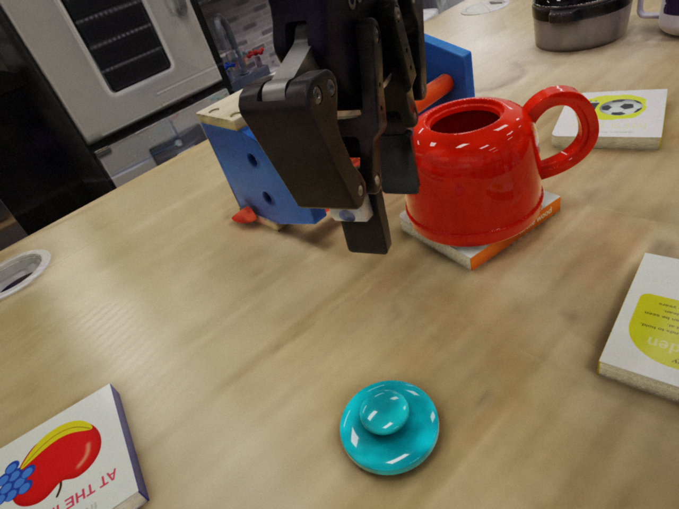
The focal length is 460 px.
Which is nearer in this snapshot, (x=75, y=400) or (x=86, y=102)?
(x=75, y=400)

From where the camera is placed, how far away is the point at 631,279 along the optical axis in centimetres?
30.9

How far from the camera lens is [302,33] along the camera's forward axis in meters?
0.164

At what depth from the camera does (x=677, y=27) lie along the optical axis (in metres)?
0.577

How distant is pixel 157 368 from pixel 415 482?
0.707 ft

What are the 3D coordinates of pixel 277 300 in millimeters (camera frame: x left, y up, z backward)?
(52, -38, -385)

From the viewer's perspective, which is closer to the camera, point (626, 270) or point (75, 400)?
point (626, 270)

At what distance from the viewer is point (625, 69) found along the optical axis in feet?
1.821

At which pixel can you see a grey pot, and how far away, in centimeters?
(600,29), 60.9 centimeters

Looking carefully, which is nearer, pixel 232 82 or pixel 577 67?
pixel 577 67

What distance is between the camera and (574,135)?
443mm

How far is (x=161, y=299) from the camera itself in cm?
42.7

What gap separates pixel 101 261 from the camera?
20.19 inches

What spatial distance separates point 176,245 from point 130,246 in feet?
0.214

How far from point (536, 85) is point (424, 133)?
33.2 centimetres

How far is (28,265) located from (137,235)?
160 mm

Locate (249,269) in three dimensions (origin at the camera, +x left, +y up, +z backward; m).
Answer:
(0.084, -0.014, -0.430)

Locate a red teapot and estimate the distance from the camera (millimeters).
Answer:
(458, 183), 322 millimeters

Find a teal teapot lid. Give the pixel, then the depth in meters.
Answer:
[372, 437], 0.255 meters

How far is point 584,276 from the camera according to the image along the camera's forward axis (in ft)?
1.055
